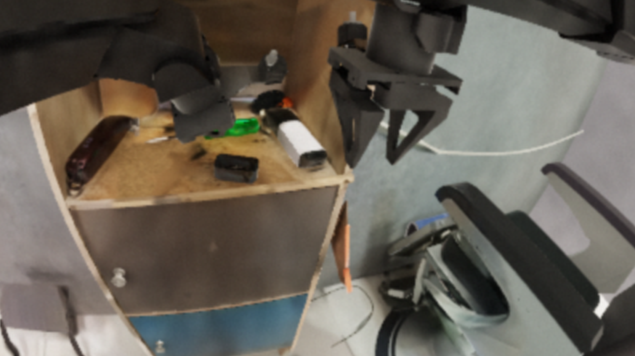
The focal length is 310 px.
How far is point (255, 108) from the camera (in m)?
0.551
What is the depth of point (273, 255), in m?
0.469
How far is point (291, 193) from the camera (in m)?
0.404
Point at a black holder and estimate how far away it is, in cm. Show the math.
Pixel: (247, 180)
Edges: (213, 165), (258, 171)
Apparent span = sqrt((258 - 213)^2 + (171 - 165)^2) = 45 px
Physical span ≈ 6.1 cm
Distance from the camera = focal length * physical span / apparent span = 310 * 6.1 / 45 = 42.0 cm
